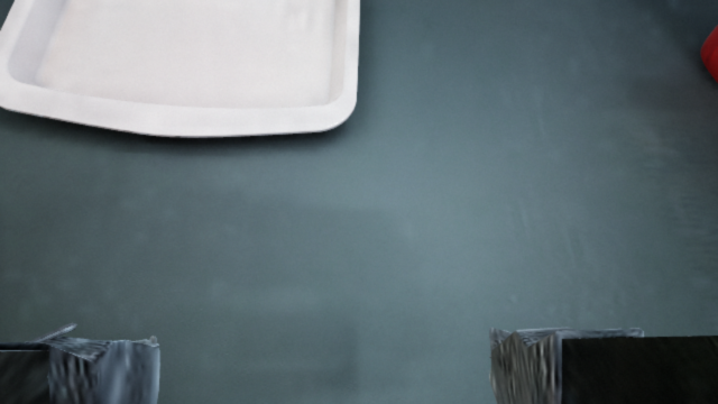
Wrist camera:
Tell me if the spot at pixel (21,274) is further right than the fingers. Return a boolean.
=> False
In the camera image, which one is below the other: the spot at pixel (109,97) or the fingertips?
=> The fingertips
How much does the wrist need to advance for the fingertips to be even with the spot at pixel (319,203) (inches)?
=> 3.3 inches
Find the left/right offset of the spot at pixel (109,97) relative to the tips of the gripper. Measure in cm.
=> Left: 9.8 centimetres
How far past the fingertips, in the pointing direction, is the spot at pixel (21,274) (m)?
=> 0.059 metres
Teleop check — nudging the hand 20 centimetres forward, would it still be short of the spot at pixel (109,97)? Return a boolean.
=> False
